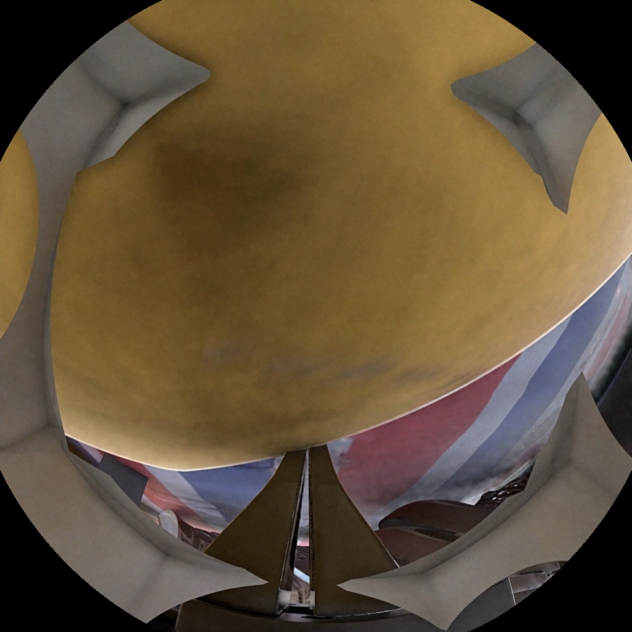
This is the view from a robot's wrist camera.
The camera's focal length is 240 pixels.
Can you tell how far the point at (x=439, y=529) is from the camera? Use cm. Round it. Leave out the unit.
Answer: 16
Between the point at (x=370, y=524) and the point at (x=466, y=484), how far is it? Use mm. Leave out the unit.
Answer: 152
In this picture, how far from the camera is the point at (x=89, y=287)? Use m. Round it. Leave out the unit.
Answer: 0.02
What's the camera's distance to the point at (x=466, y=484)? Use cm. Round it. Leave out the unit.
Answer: 19
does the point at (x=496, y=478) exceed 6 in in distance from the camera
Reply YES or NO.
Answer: YES
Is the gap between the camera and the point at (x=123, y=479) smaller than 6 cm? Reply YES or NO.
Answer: NO
